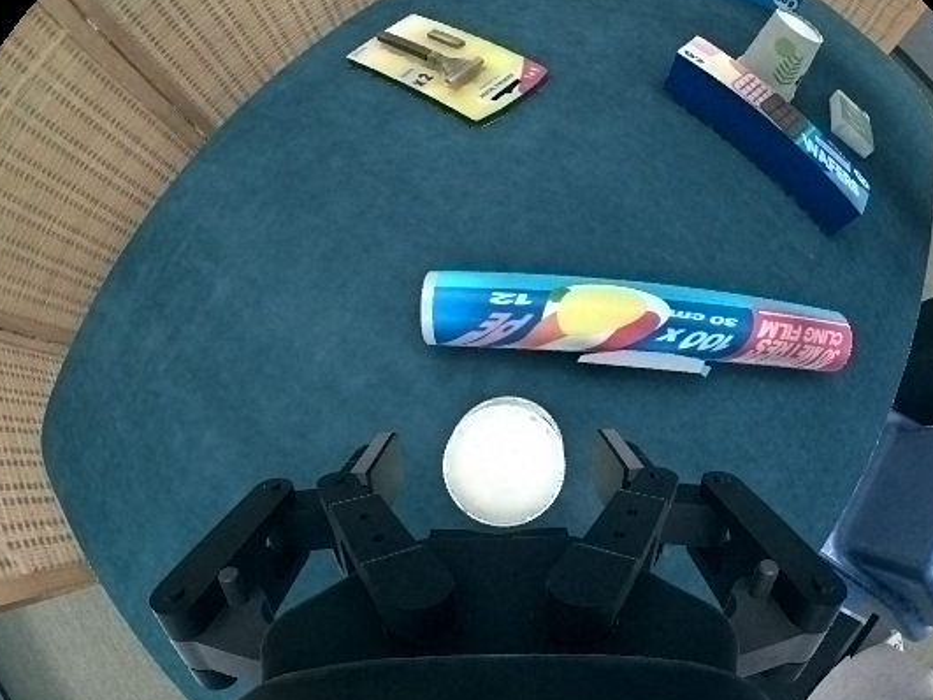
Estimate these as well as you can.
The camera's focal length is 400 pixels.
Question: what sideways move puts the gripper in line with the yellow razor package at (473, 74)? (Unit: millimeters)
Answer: Should be 18 mm to the left.

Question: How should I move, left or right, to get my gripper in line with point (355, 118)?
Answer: Pretty sure it's left.

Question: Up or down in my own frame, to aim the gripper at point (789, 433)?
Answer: You'd move down.

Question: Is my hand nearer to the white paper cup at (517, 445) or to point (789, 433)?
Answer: the white paper cup at (517, 445)

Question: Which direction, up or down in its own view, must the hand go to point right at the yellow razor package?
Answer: Up in the wrist-cam view.

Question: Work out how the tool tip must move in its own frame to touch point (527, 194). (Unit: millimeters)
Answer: The gripper should go 24 mm to the right, 130 mm up and 157 mm forward.

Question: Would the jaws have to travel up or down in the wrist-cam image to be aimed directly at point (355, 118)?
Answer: Looks like up.

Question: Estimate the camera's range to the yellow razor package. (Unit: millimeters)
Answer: Approximately 282 mm.

